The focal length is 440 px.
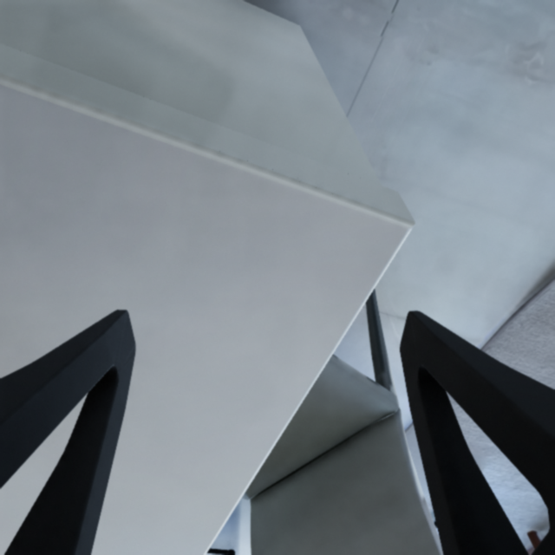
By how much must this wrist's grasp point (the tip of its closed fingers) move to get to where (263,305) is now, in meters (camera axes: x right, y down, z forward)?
(-0.006, 0.002, 0.132)

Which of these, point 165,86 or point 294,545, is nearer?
point 165,86

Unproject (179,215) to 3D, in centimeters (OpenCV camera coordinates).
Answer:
(-4.8, -3.0, 21.7)

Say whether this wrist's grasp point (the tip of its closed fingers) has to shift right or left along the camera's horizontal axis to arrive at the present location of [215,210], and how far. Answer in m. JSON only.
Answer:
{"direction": "left", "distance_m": 0.028}

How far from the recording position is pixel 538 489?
6.4cm

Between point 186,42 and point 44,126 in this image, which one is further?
point 186,42

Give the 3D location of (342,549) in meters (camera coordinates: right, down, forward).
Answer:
(0.113, 0.478, 0.777)

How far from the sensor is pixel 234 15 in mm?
684

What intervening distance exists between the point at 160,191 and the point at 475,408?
170 millimetres

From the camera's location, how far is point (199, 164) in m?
0.202

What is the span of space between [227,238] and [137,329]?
8.4cm

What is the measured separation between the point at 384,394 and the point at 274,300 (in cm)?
63.5

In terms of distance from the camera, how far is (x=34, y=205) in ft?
0.697

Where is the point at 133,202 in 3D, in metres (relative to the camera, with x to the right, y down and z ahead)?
(-0.069, -0.036, 0.212)

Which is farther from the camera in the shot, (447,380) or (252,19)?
(252,19)

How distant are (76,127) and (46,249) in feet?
0.226

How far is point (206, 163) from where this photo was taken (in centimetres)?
20.2

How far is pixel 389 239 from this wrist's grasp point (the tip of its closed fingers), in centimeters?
12.8

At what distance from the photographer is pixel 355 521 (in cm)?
77.9

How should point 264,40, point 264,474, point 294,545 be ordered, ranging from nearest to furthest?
1. point 264,40
2. point 294,545
3. point 264,474

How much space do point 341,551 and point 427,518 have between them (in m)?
0.184

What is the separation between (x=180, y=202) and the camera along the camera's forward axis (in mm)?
213

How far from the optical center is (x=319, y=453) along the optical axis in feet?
2.939

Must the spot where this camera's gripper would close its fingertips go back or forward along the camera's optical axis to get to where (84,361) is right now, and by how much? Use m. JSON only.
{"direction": "back", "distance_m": 0.031}

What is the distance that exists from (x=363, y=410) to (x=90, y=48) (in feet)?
2.365

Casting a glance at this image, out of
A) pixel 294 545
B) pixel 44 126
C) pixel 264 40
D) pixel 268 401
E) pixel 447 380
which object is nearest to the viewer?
pixel 447 380

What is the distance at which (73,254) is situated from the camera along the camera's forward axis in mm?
229
